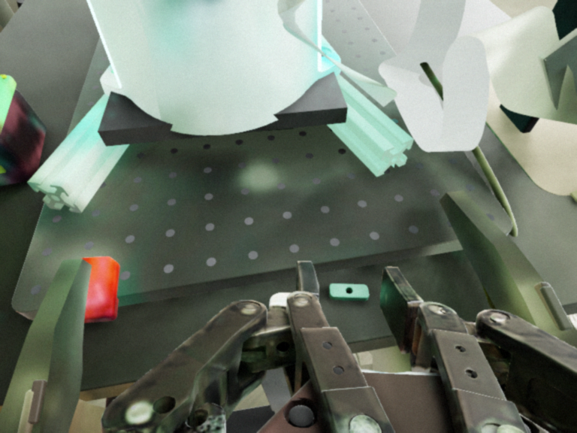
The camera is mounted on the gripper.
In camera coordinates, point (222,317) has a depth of 11 centimeters.
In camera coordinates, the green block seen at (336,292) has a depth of 20 centimeters.
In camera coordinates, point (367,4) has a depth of 45 centimeters.
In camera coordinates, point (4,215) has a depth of 25 centimeters.
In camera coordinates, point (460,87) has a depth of 21 centimeters.
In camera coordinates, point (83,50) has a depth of 40 centimeters.
